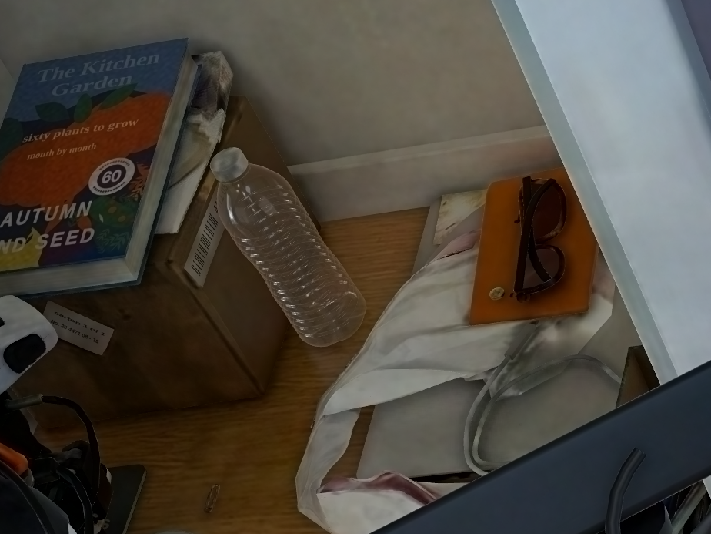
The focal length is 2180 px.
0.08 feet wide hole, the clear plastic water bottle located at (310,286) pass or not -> Nope.
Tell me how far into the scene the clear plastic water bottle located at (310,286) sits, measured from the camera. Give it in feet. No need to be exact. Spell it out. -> Six feet.
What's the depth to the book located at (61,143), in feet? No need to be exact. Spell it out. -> Six feet.
